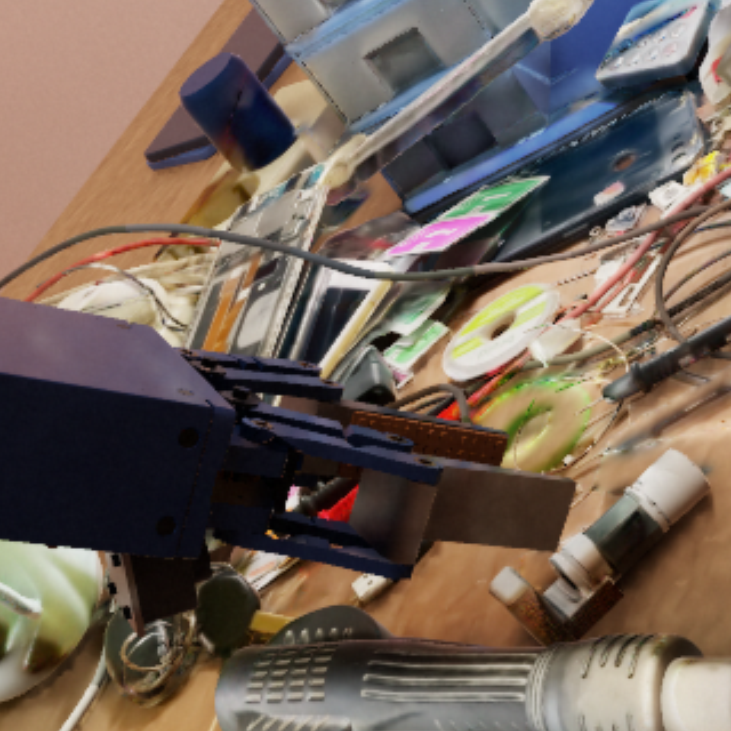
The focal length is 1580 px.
Between the small cylindrical fitting at x=592, y=556 and pixel x=97, y=375, the one more in the foreground is pixel x=97, y=375.
The camera's distance to pixel x=355, y=407 is greater than its distance to the hot air gun at x=659, y=697 by 6.1cm.
The segment joining the small cylindrical fitting at x=592, y=556 and the hot air gun at x=659, y=697 has a length of 8.2cm.
The distance between the lens and pixel x=613, y=62 is 70.6cm.
Along the camera's viewing axis, pixel x=343, y=320 is 67.3cm out.
The straight-line distance between pixel x=613, y=62 and pixel x=560, y=195 is 6.8cm.
